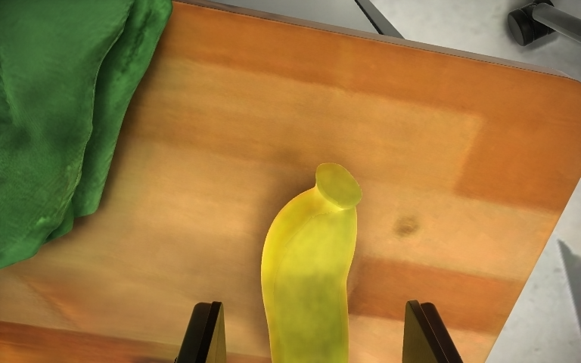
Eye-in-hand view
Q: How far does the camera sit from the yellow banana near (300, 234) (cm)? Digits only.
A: 14.8
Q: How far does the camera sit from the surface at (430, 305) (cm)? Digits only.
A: 12.9
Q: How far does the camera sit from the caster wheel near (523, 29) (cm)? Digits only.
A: 65.6
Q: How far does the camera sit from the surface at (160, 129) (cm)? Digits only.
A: 16.4
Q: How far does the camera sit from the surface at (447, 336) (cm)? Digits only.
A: 11.6
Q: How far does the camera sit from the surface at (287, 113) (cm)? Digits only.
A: 16.1
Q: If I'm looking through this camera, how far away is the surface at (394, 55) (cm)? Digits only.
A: 15.2
